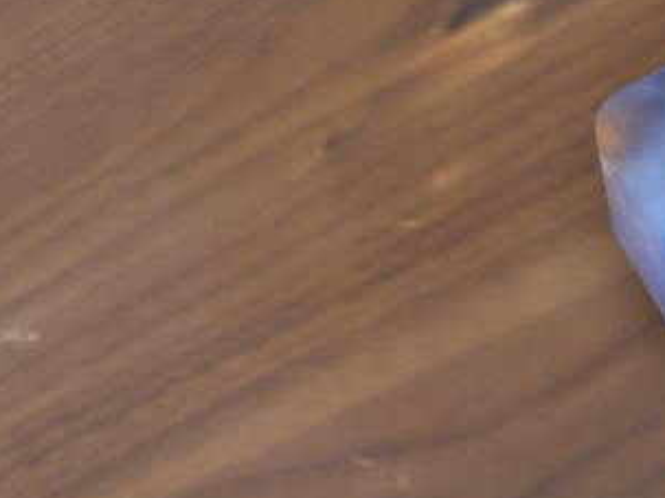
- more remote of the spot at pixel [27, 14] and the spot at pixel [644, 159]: the spot at pixel [27, 14]
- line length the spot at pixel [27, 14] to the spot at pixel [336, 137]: 9.6 centimetres
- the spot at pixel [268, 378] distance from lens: 25.0 centimetres
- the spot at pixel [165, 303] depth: 26.3 centimetres
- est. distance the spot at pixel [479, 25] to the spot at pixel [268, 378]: 9.2 centimetres
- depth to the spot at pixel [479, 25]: 26.7 centimetres
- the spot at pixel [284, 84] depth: 27.6 centimetres
